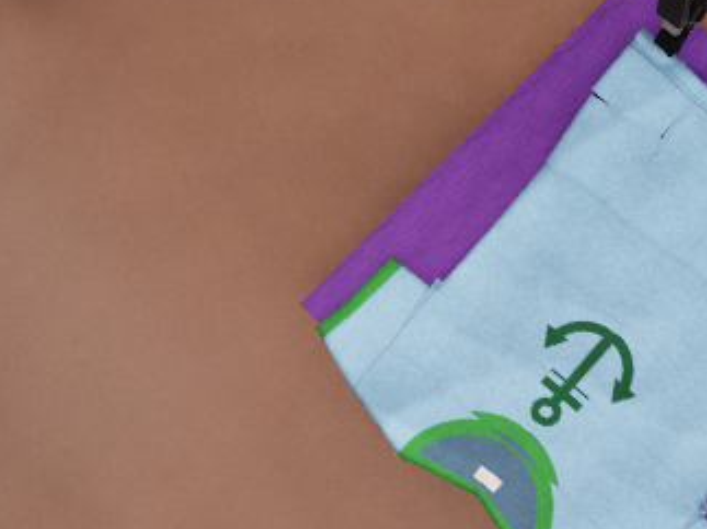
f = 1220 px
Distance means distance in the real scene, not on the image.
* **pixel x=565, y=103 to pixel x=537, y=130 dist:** 3.9 centimetres.
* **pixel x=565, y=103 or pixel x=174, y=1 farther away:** Pixel x=174, y=1.
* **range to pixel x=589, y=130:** 114.9 centimetres.
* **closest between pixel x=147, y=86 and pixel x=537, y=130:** Pixel x=537, y=130.
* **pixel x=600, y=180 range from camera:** 114.1 centimetres.
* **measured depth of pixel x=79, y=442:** 130.0 centimetres.
